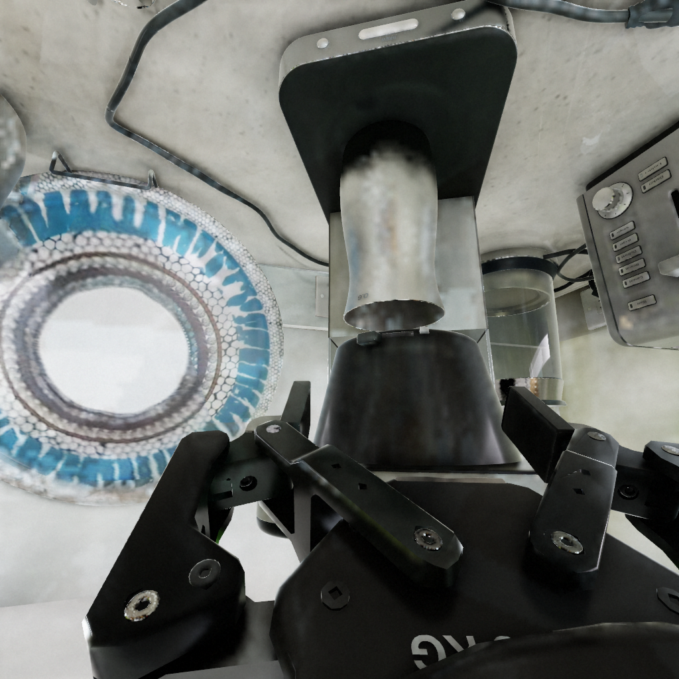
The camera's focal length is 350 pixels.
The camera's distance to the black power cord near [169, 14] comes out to 21.7 cm.
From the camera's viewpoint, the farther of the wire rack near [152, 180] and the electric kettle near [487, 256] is the electric kettle.
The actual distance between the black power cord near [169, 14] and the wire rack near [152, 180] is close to 21.6 cm.
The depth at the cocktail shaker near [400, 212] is 26.7 cm.
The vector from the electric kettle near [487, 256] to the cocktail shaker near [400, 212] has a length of 37.2 cm.
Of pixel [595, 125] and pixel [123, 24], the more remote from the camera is pixel [595, 125].
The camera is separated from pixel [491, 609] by 6.1 cm.
